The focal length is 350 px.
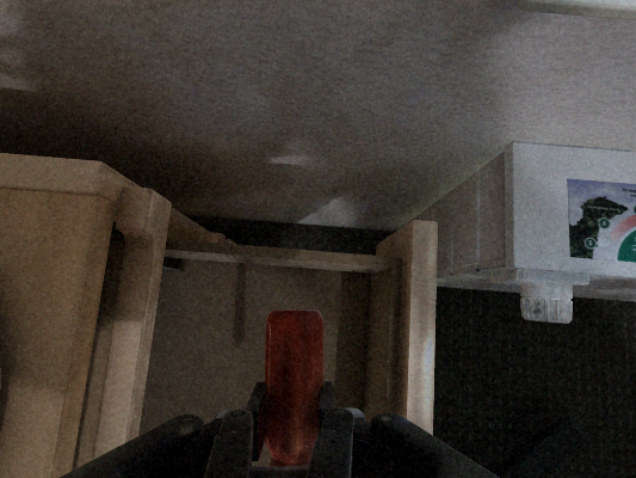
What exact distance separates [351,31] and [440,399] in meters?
0.896

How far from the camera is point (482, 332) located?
913mm

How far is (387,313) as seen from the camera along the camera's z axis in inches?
11.16

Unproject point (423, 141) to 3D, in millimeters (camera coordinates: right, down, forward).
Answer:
(107, -99, 361)

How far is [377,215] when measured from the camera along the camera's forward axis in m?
0.689

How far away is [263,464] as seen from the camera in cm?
33.9

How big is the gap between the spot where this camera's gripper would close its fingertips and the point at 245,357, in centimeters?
17.9

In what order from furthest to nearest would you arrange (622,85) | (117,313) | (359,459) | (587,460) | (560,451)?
1. (587,460)
2. (560,451)
3. (622,85)
4. (117,313)
5. (359,459)

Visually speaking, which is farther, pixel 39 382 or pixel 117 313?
pixel 117 313

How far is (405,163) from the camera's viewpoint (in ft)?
1.379

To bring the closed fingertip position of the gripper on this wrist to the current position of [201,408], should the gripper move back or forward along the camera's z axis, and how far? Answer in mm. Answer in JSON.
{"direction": "forward", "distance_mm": 157}

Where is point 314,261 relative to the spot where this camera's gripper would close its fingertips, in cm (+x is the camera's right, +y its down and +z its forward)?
(0.9, -6.8, 9.2)

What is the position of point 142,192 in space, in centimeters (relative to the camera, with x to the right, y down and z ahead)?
(-10.8, -2.8, 21.7)

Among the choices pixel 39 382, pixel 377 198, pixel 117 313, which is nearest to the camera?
pixel 39 382

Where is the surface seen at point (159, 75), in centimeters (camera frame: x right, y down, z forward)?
(-12.7, -13.0, 28.2)

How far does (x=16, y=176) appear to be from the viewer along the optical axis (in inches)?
7.64

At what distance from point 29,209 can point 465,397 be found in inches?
37.95

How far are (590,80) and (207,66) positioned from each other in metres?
0.274

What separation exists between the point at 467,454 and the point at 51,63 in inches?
41.64

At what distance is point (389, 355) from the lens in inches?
10.64

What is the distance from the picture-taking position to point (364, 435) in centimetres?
13.6

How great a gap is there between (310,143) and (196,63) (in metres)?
0.152

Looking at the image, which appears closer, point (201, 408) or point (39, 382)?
point (39, 382)

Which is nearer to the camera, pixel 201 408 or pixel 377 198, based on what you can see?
pixel 201 408

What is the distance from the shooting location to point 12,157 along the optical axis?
0.196 m

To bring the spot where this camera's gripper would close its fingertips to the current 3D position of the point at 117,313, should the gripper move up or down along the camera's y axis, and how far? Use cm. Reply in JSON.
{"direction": "up", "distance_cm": 3.9}

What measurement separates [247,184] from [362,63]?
0.337 meters
